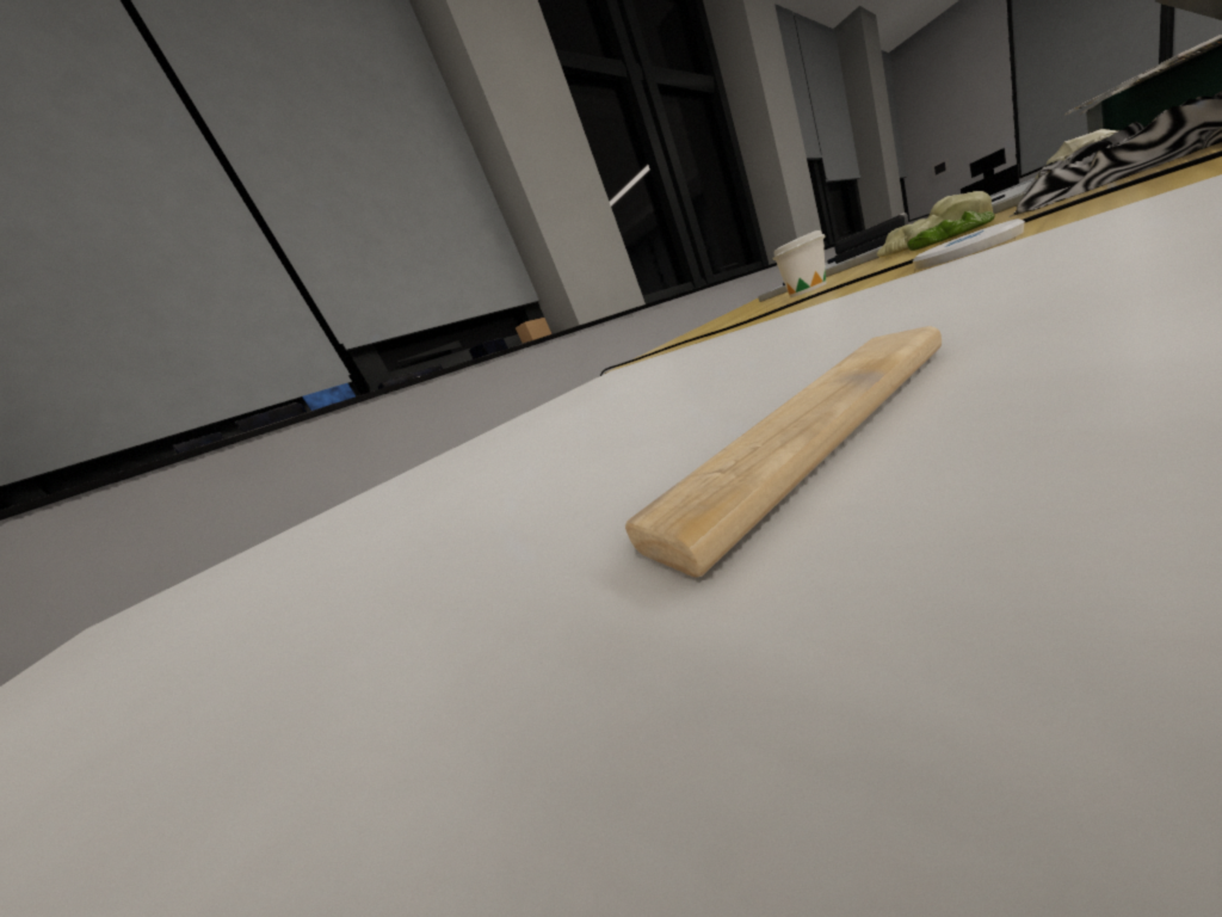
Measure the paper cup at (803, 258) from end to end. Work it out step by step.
Actual size ≈ 8.2 cm
Edge pixels: (795, 240), (816, 287)
Size in pixels = √((816 - 795)² + (287 - 240)²) = 51 px
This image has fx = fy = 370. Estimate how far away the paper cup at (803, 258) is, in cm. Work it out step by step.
Distance = focal length · actual size / size in pixels = 370 · 8.2 / 51 = 59.5 cm
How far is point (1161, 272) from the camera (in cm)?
12.4
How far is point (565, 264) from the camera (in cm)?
162.1
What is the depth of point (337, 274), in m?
1.320
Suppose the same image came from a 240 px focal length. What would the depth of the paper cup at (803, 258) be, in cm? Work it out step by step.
Distance = focal length · actual size / size in pixels = 240 · 8.2 / 51 = 38.6 cm
